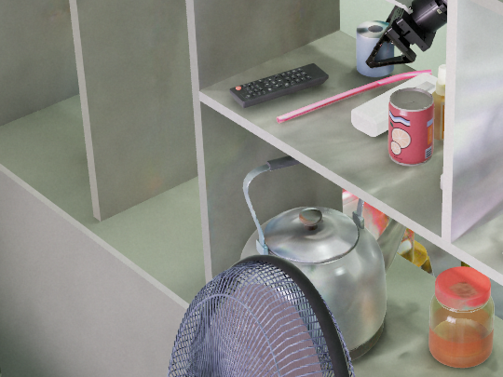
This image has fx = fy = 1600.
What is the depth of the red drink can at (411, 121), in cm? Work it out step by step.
Real span ≈ 10.9 cm
Edge pixels: (411, 87), (411, 166)
Span in the image = 166 − 87 = 79 px
Depth = focal length × real span ÷ span in the image = 1600 × 10.9 ÷ 79 = 220.8 cm
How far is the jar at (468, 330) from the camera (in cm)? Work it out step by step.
Real span ≈ 9.8 cm
Edge pixels: (429, 329), (493, 332)
Span in the image = √((493 − 429)² + (332 − 329)²) = 64 px
Depth = focal length × real span ÷ span in the image = 1600 × 9.8 ÷ 64 = 245.0 cm
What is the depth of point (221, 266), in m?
2.56
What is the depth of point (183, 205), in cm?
282.1
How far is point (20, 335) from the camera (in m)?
3.16
